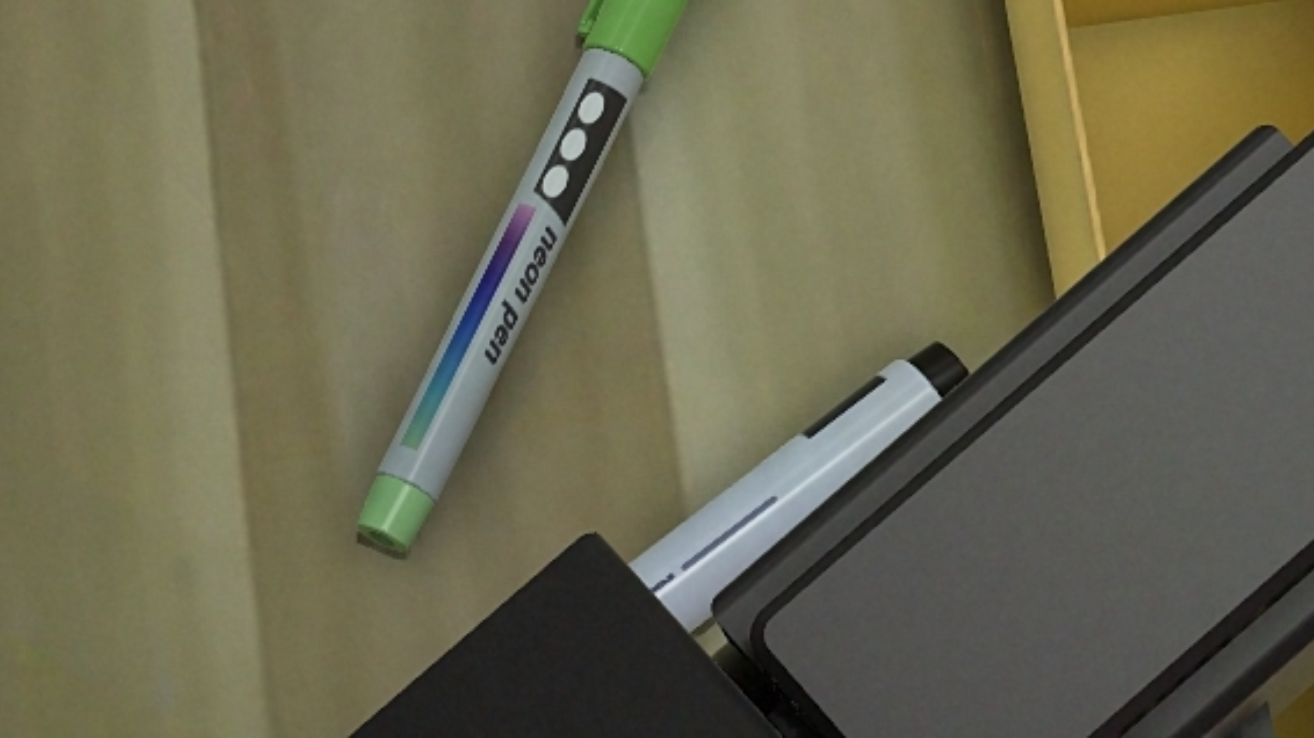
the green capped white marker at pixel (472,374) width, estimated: 1.2 cm
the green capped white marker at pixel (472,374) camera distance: 105.3 cm
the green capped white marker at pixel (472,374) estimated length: 10.0 cm
